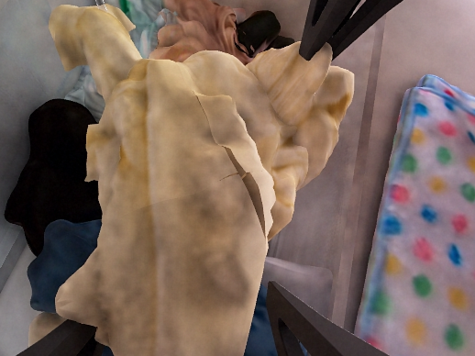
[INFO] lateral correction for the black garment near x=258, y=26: right
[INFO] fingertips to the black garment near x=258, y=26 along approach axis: 24.9 cm
